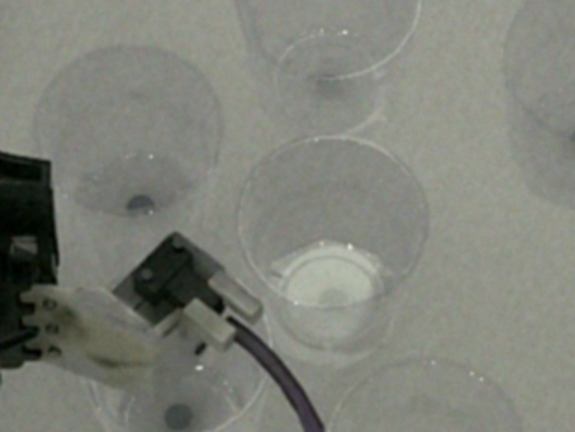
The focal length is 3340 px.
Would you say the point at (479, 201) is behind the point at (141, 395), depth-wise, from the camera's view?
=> Yes.
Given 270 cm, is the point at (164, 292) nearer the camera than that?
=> Yes.
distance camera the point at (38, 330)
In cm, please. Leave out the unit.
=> 122
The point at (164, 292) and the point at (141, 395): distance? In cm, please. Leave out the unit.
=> 5
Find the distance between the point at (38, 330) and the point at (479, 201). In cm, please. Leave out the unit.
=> 36
